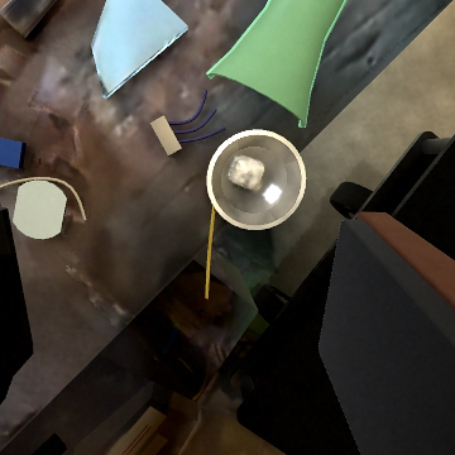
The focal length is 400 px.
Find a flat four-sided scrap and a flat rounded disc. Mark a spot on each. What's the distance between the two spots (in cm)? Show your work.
Flat four-sided scrap: at (121, 23), depth ~ 14.8 cm
Flat rounded disc: at (32, 220), depth ~ 15.9 cm
Gap in the image plane ~ 8.2 cm
Depth gap = 15.9 - 14.8 = 1.1 cm
Straight-line distance = sqrt(gap in the image plane**2 + depth gap**2) = sqrt(8.2**2 + 1.1**2) = 8.3 cm
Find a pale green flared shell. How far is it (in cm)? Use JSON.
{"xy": [268, 63], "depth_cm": 14.2}
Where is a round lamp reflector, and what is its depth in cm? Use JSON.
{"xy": [254, 181], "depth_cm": 15.4}
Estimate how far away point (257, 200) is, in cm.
16.1
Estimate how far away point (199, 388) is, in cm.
60.6
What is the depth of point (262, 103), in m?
0.159
